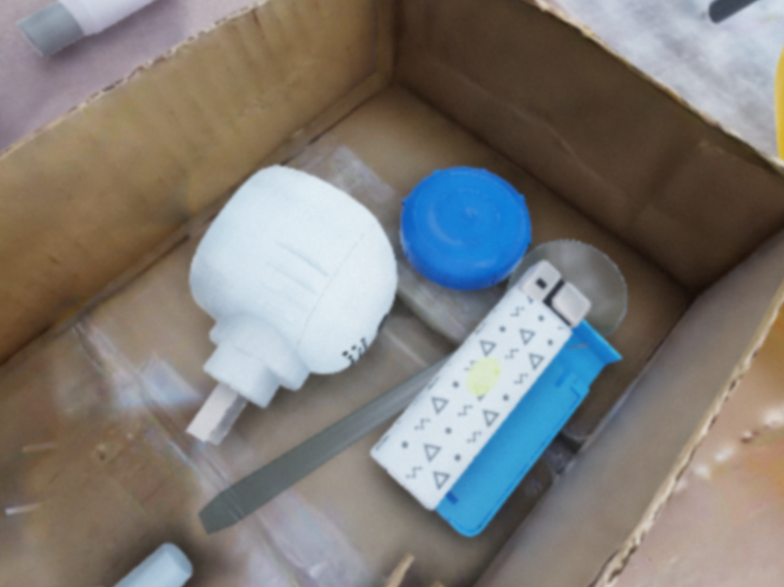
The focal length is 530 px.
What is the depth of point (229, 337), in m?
0.15
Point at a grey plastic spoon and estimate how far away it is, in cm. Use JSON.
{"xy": [347, 432], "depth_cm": 17.0}
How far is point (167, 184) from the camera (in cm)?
19.0
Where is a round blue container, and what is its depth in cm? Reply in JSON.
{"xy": [450, 238], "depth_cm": 19.2}
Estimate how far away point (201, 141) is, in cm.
19.0
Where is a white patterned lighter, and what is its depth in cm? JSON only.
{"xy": [502, 348], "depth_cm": 16.1}
